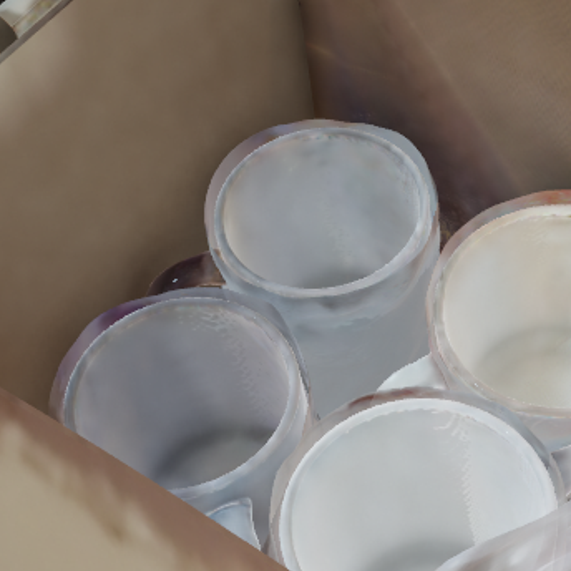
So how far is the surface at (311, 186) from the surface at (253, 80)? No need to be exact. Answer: Roughly 0.05 metres
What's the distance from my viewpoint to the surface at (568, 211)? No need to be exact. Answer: Roughly 0.43 metres
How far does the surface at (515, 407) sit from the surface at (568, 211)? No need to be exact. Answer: Roughly 0.09 metres
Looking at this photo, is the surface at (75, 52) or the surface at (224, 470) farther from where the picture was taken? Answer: The surface at (224, 470)
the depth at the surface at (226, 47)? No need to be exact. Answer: Roughly 0.43 metres
